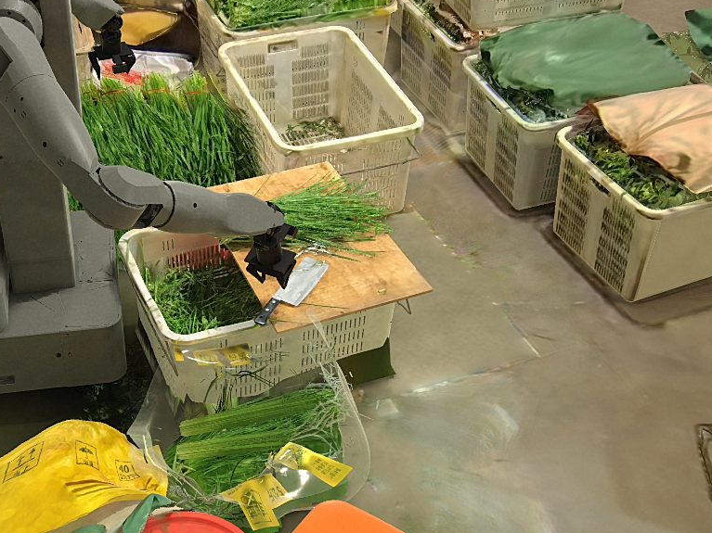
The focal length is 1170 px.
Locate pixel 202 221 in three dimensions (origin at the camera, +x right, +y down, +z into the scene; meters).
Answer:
(-0.310, -0.092, 2.360)

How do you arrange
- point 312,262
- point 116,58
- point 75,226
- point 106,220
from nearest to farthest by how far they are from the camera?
point 106,220
point 312,262
point 75,226
point 116,58

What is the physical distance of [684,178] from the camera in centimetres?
322.2

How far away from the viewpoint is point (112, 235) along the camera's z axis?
10.248 ft

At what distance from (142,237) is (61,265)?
0.754 feet

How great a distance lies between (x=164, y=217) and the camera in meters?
2.293

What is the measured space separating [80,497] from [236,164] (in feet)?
5.110

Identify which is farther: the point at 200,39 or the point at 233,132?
the point at 200,39

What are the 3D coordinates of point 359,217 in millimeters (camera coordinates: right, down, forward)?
(10, -129, 3076)

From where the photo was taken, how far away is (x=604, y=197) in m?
3.340

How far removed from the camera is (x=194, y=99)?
3.799 meters

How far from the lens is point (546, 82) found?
3.571m

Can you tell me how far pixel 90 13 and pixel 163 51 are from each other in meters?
0.871

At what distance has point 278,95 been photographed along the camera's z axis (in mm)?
3993

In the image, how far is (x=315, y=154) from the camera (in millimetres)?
3385

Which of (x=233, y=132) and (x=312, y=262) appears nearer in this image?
(x=312, y=262)

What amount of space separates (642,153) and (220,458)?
4.873 feet

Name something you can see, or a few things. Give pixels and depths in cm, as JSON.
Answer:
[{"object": "yellow sack", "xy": [17, 513], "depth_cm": 224.6}, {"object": "wooden cutting board", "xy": [353, 278], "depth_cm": 288.1}, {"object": "empty white crate", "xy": [358, 124], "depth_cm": 394.7}, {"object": "steel cleaver", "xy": [291, 296], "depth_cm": 280.6}]
